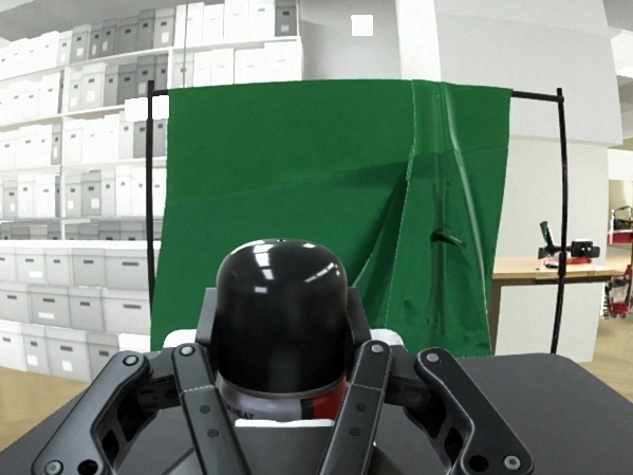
Camera-to-black can lid at <280, 347> range (cm)? No need to be exact.
14 centimetres
What is the distance between the camera and point <390, 351> (cm)? No need to be exact.
14 centimetres
Determine the distance from the black can lid at <280, 347> to point <174, 405>. In cm, please. No need to be exact.
4 centimetres
Would point <264, 310> be more than 30 centimetres from the camera in this shot?
no
Based on this photo, what's the distance between point <244, 328> and point <264, 310> (cm)? No need to be exact.
1 centimetre
